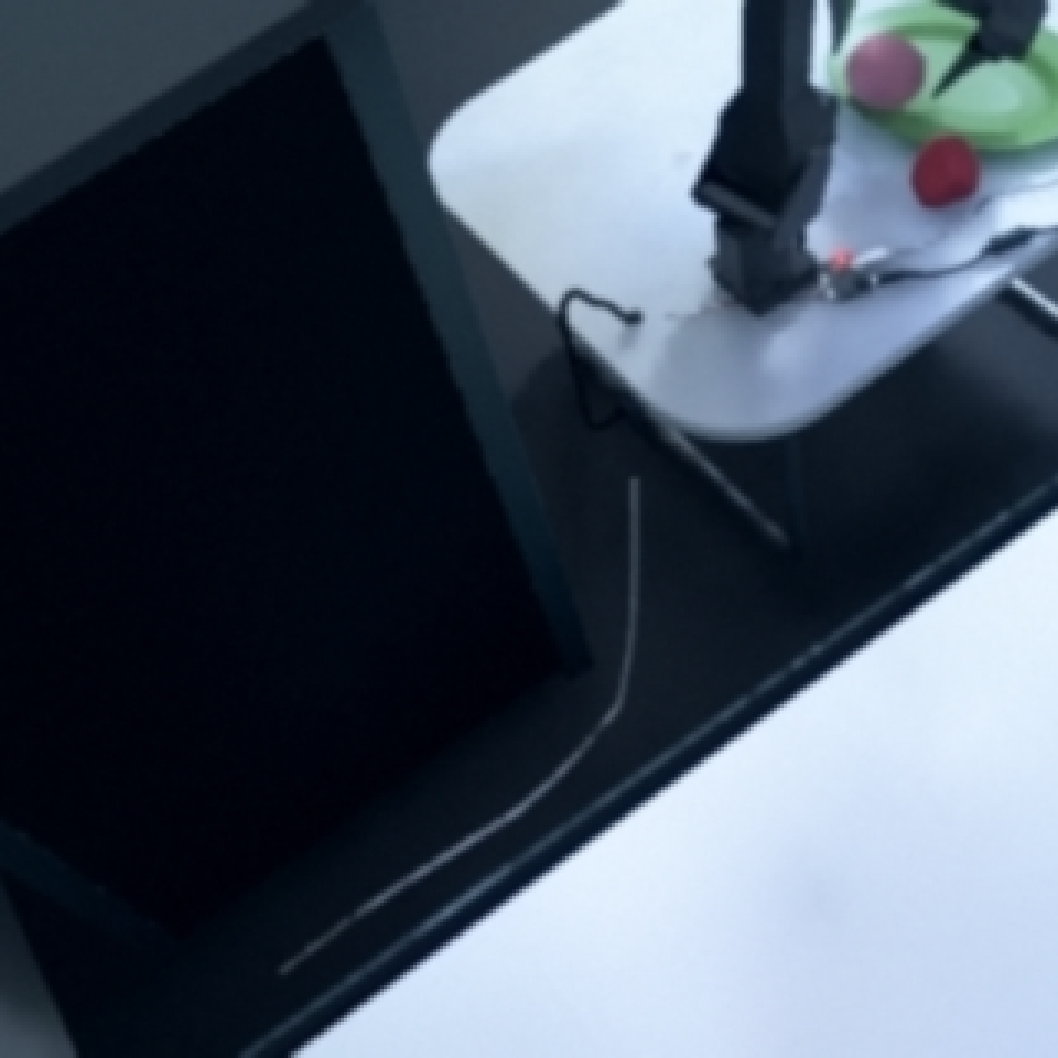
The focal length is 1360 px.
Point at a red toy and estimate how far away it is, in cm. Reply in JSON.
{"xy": [953, 173], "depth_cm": 107.4}
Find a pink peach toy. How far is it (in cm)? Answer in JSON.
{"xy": [887, 84], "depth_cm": 111.6}
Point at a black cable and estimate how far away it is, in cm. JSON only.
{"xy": [1016, 239], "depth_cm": 105.5}
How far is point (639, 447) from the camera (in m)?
1.454
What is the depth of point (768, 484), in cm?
139.3
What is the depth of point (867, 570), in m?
1.315
